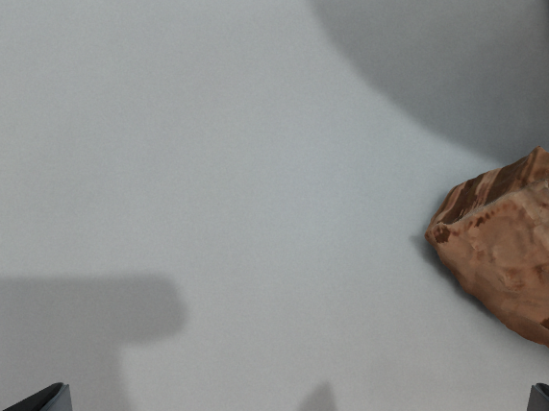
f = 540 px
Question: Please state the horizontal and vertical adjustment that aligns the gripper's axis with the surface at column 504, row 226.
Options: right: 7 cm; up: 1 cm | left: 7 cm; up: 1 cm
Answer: right: 7 cm; up: 1 cm

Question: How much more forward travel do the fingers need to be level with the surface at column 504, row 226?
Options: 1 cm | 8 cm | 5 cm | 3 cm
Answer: 8 cm

